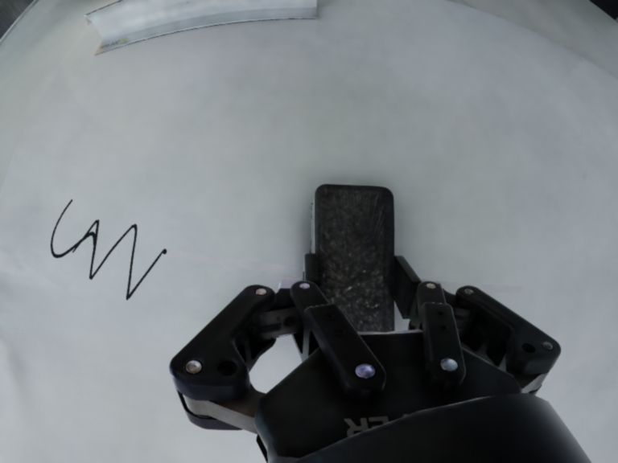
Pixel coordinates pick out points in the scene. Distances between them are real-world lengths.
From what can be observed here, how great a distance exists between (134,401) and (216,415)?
0.518ft

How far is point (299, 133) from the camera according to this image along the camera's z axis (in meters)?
0.220

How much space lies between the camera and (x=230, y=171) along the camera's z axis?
0.212m

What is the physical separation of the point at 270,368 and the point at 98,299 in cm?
14.9

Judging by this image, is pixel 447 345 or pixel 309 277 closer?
pixel 447 345

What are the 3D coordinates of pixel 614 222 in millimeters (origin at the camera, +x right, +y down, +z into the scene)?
(357, -11, 200)

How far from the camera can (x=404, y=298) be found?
0.141 m

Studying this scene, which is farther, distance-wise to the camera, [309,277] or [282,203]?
[282,203]

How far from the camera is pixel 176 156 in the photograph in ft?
0.710

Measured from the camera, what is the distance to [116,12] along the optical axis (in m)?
0.237

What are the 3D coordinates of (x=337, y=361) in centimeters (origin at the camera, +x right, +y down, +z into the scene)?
(0.8, 3.6, 7.4)

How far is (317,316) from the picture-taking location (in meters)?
0.094

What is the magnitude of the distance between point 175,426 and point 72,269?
15.7 centimetres

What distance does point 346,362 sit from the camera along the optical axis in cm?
7.3

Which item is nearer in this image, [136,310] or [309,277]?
[309,277]

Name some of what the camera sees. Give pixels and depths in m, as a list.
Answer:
- scribble stroke [163, 251]: 0.195 m

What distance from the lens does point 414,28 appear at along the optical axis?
263 mm

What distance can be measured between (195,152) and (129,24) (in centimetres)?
26.3
